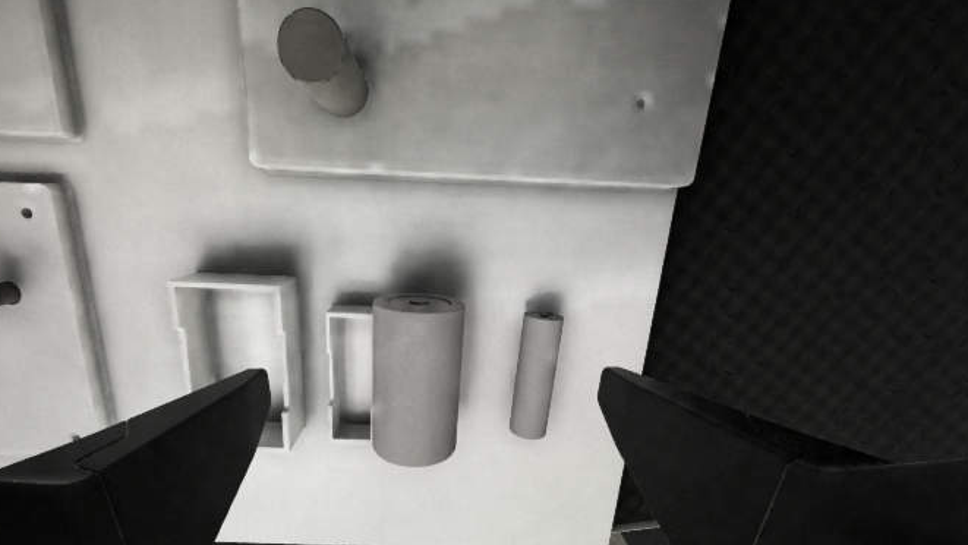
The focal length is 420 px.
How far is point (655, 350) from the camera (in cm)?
18.2
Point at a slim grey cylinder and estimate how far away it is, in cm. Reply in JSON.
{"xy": [529, 393], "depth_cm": 16.3}
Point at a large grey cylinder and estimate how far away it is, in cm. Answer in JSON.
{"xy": [432, 336], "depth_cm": 13.8}
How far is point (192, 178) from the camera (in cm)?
15.4
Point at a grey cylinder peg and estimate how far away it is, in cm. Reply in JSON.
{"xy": [337, 76], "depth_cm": 10.3}
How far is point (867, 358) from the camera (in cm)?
18.3
